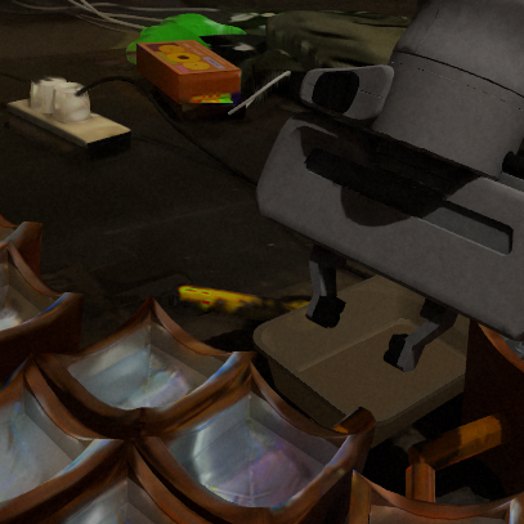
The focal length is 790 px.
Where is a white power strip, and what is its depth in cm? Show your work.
Location: (39, 119)
Edges: (29, 98), (131, 150)
Size in pixels = √((131 - 29)² + (150 - 98)²) = 114 px
True size ≈ 14.6 cm
Depth = focal length · true size / size in pixels = 790 · 14.6 / 114 = 101.2 cm
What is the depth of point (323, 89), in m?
0.46
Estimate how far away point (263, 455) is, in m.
0.45
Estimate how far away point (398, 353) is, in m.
0.46
